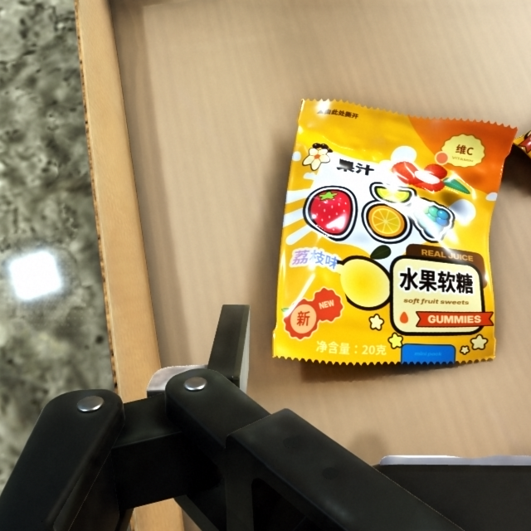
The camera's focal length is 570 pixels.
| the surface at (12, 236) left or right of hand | left |
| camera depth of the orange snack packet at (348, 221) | 0.219 m |
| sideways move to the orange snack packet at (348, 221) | 0.011 m left |
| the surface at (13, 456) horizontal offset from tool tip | 0.136 m left |
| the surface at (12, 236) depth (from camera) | 0.239 m |
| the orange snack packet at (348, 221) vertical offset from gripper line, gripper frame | 0.014 m up |
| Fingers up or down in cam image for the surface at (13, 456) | down |
